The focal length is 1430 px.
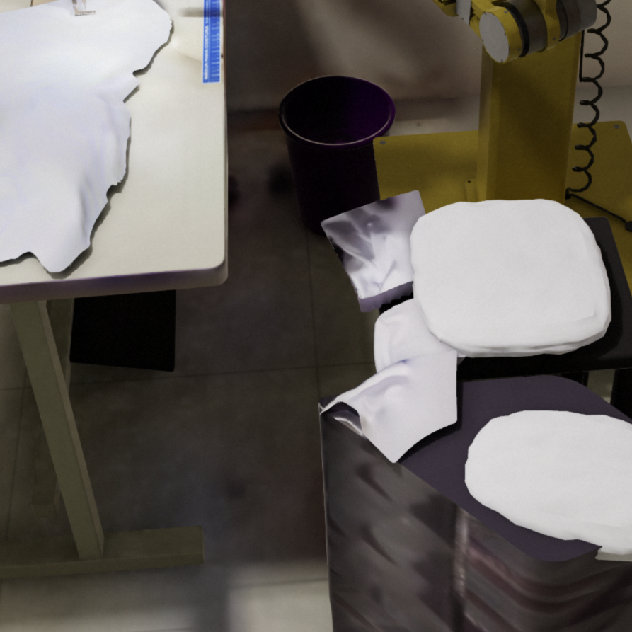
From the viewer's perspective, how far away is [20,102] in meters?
2.035

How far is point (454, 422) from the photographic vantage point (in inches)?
73.10

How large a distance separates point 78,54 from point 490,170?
2.497ft

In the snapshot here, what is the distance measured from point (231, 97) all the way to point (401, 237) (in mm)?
1352

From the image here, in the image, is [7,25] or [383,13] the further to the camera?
[383,13]

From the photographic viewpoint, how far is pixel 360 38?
324.0cm

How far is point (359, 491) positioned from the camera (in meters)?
1.950

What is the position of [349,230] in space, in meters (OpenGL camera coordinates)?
(0.050, 0.127, -2.123)

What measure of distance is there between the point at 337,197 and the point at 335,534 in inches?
40.66

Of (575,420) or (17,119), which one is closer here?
(575,420)

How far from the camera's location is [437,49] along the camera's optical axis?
10.739ft

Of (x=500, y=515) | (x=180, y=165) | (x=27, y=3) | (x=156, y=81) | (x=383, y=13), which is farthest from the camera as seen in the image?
(x=383, y=13)

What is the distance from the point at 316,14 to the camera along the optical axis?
3188 mm

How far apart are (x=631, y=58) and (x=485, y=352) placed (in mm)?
1620

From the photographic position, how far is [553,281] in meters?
1.982

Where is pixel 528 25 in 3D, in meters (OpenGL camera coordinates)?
(0.280, 0.382, -1.887)

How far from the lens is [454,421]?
185.7 cm

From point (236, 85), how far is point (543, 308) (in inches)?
60.73

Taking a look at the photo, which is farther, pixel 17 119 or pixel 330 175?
pixel 330 175

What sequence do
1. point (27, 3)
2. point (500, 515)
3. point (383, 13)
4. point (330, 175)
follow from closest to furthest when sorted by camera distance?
point (500, 515), point (27, 3), point (330, 175), point (383, 13)

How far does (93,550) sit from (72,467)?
0.225m

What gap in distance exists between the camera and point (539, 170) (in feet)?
8.186

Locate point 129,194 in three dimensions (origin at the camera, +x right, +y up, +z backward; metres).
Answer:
(-0.251, 0.164, -1.934)
